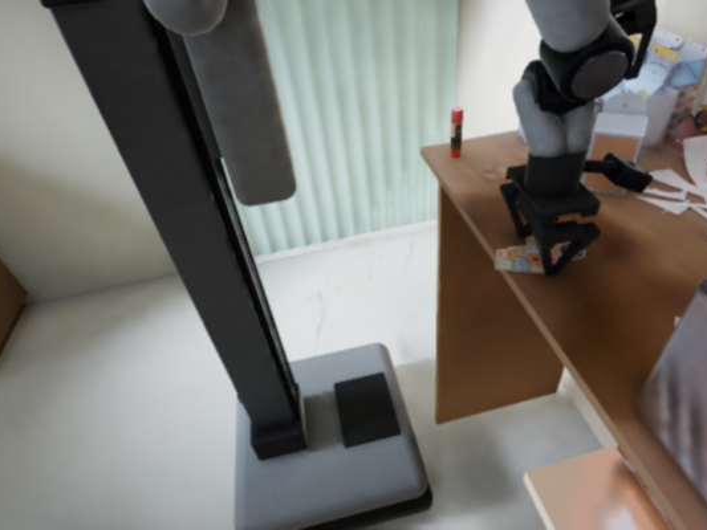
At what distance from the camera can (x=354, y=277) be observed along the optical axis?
75.76 inches

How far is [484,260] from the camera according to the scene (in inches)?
37.97

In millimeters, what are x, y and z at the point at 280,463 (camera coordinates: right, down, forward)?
(-182, 499, 1135)

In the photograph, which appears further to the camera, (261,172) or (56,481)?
(56,481)

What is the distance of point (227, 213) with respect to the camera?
731 mm

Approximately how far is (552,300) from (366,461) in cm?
78.5

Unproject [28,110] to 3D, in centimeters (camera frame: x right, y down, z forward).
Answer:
(-109.4, -52.1, 156.7)

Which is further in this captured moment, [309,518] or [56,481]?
[56,481]

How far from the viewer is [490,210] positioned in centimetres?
64.0

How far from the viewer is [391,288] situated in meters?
1.847

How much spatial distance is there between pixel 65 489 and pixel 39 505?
7.0 cm

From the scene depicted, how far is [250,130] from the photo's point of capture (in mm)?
609

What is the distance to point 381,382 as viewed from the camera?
1.272 metres

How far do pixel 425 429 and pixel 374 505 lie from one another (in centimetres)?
34.2

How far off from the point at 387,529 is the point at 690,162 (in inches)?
42.12

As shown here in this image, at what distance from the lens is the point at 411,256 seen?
1.989 meters

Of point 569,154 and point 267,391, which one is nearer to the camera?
point 569,154
